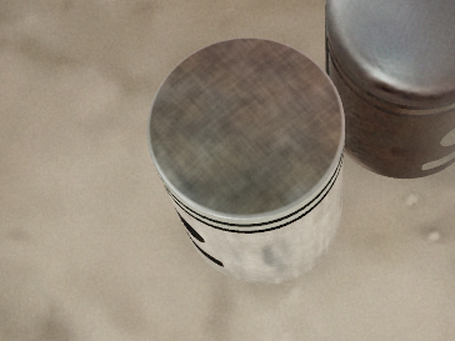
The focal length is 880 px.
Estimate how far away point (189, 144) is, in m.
0.245
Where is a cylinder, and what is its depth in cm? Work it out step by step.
Location: (236, 101)
Edge pixels: (152, 161), (343, 161)
Apparent span = 343 - 152 = 191 px
True span ≈ 5.3 cm
Depth = focal length * true span / apparent span = 880 * 5.3 / 191 = 24.4 cm
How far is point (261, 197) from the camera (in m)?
0.242
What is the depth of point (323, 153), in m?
0.245
